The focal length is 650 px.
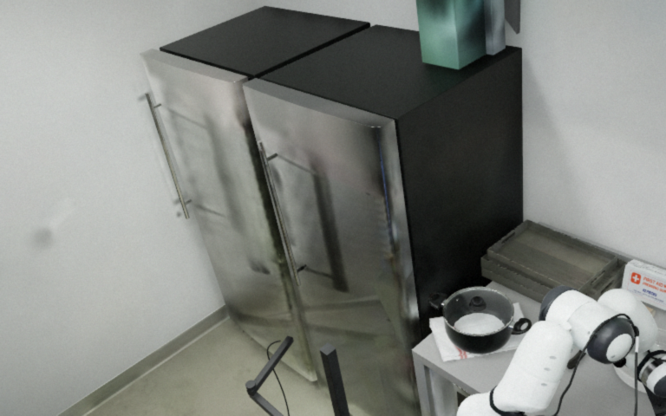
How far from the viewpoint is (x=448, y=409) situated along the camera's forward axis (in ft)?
8.240

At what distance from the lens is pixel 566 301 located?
145.0cm

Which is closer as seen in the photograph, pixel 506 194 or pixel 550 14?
pixel 550 14

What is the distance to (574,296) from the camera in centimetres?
145.3

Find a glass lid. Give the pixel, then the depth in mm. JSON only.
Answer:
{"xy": [492, 319], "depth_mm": 2206}

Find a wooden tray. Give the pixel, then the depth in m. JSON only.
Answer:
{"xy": [549, 246], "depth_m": 2.558}

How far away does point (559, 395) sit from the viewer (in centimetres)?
205.6

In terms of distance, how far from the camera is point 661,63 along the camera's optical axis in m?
1.970

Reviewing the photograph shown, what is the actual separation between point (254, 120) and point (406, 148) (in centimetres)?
72.1

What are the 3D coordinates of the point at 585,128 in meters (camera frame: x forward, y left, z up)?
(2.284, -0.894, 0.281)

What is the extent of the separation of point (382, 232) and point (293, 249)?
694mm

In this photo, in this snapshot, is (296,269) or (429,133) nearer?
(429,133)

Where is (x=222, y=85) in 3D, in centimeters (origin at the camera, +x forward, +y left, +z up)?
(254.9, 43.6, 48.4)

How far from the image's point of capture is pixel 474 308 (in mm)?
2246

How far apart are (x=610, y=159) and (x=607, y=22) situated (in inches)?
19.18

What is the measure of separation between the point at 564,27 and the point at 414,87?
1.751 ft

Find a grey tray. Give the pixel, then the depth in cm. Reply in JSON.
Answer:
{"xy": [523, 282], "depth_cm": 243.5}

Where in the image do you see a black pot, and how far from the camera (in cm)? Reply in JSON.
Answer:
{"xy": [477, 347], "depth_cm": 220.9}

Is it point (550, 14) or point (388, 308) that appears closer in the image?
point (550, 14)

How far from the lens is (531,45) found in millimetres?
2289

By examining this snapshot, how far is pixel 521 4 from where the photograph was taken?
7.344 feet
